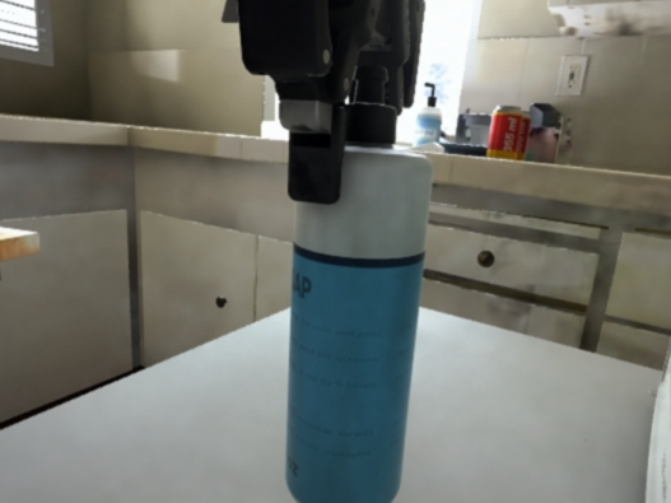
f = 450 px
Depth estimate for the can located at (509, 134), please. (Unit: cm) Number only.
Answer: 96
Which is nearer in depth, the hand soap located at (429, 125) or the blue bottle located at (374, 251)?
Answer: blue bottle
Give me the depth of the surface at (621, 371). (Unit: cm) Number only.
Answer: 48
How far apart, point to point, are the can located at (509, 134) and the blue bottle located at (374, 251)? (Unit: cm) Number only.
Answer: 90
Please identify which of the surface at (504, 357) and the surface at (430, 126) is nearest the camera.
Answer: surface at (504, 357)
How much depth separates the surface at (387, 373) from the surface at (116, 425)? (Unit: cm) Number only.
Answer: 15
The hand soap located at (429, 125) to the surface at (392, 307), how far? (Unit: cm) Number only.
Answer: 106
